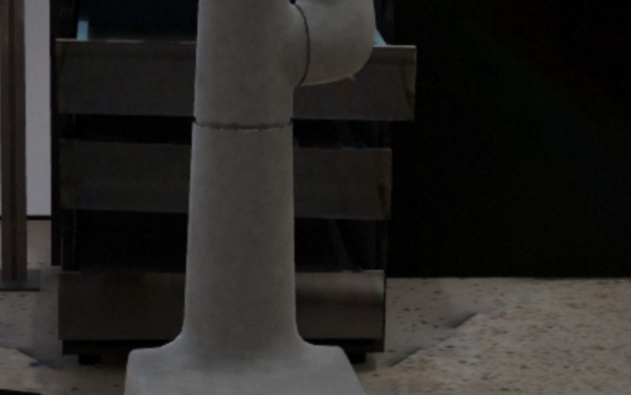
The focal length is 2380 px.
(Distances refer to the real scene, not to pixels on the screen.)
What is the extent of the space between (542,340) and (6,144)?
1.195 m

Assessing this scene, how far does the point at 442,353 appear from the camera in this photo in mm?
4687

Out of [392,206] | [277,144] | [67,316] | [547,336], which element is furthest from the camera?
[392,206]

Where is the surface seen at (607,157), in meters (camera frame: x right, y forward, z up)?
(0.634, 5.163, 0.088)

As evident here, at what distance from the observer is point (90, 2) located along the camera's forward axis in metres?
4.609

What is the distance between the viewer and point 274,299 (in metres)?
3.741

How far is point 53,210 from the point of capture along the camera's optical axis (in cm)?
519.3

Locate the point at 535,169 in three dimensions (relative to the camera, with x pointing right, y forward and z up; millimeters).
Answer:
(476, 5156, 60)

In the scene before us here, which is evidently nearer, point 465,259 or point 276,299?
point 276,299

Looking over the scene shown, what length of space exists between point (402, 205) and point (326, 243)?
0.840 feet

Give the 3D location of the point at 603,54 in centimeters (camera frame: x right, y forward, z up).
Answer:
(61.7, 510.5, 30.6)

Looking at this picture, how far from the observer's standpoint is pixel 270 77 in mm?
3670

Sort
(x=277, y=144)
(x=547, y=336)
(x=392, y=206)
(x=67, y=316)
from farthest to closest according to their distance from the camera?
1. (x=392, y=206)
2. (x=547, y=336)
3. (x=67, y=316)
4. (x=277, y=144)

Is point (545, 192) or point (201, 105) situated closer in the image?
point (201, 105)

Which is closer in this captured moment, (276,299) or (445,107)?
(276,299)

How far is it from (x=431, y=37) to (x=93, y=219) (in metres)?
0.815

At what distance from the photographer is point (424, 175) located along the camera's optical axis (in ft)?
16.857

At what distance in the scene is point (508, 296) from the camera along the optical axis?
5.076 m

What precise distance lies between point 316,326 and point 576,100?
3.090ft

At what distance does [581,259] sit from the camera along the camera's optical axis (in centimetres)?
521.7

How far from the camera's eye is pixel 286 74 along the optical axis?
3694mm

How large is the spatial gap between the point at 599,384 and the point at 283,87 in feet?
3.757

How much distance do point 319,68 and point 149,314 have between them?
0.936m
